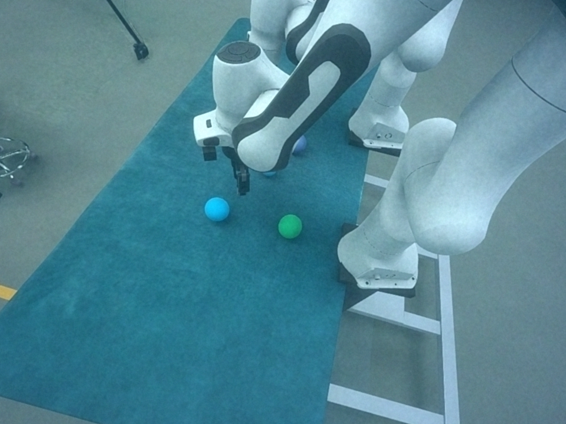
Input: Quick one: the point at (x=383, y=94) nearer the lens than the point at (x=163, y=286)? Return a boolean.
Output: false
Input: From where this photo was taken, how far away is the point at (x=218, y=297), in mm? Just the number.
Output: 669
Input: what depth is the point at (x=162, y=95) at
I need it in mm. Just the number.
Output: 1993
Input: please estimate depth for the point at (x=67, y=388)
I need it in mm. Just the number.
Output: 545
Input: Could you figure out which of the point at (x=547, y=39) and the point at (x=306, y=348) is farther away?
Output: point at (x=306, y=348)
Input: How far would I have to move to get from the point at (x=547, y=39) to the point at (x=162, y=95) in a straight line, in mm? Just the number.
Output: 2131
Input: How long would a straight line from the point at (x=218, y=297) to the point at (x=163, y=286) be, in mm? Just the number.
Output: 131
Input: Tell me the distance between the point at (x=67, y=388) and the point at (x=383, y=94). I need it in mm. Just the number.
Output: 1038
